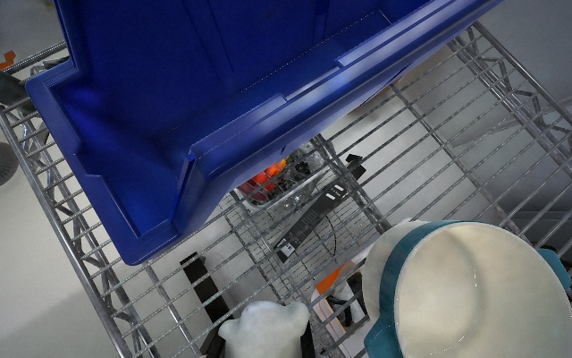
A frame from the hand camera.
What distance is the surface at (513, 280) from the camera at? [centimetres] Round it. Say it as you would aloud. fifteen centimetres
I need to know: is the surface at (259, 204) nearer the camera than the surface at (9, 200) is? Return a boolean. true
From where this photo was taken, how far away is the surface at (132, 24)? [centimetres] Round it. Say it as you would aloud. eleven centimetres
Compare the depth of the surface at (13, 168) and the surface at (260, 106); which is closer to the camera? the surface at (260, 106)
